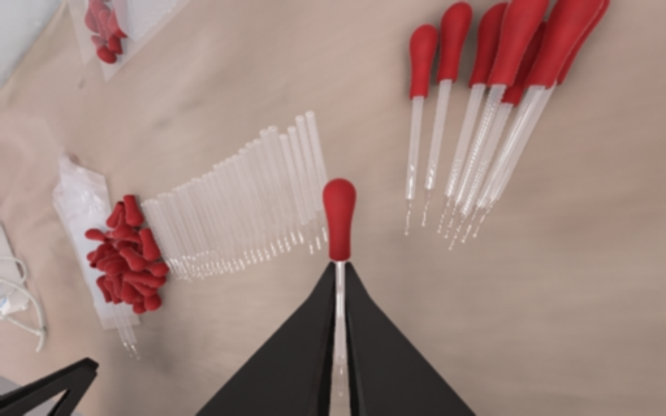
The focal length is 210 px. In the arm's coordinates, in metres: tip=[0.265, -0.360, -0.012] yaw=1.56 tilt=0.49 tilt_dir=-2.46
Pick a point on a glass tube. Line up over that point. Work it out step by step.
Glass tube: pixel (242, 207)
Where the gripper would land: (363, 244)
Gap right in the image ~ -0.105 m
Gap up in the image ~ 0.024 m
Image right, in the arm's axes = (cos(yaw), sin(yaw)) = (cos(1.56), sin(1.56)) = (0.011, 1.000)
Image up, in the arm's axes = (-sin(yaw), cos(yaw)) = (-1.000, 0.011)
Move = gap right * image right + gap up * image up = -0.105 * (0.011, 1.000) + 0.024 * (-1.000, 0.011) = (-0.025, -0.105) m
Goal = tip + move = (0.265, -0.360) + (-0.025, -0.105) = (0.240, -0.465) m
Length of the move = sqrt((-0.025)**2 + (-0.105)**2) = 0.108 m
Lined up before moving (within 0.02 m)? 0.108 >= 0.02, so no
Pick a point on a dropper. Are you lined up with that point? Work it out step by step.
Dropper: pixel (520, 11)
Where the gripper would land: (363, 244)
Gap right in the image ~ 0.074 m
Gap up in the image ~ 0.117 m
Image right, in the arm's axes = (cos(yaw), sin(yaw)) = (cos(1.56), sin(1.56)) = (0.011, 1.000)
Image up, in the arm's axes = (-sin(yaw), cos(yaw)) = (-1.000, 0.011)
Move = gap right * image right + gap up * image up = 0.074 * (0.011, 1.000) + 0.117 * (-1.000, 0.011) = (-0.116, 0.075) m
Goal = tip + move = (0.265, -0.360) + (-0.116, 0.075) = (0.149, -0.285) m
Length of the move = sqrt((-0.116)**2 + 0.075**2) = 0.138 m
Lined up (within 0.02 m)? 0.138 >= 0.02, so no
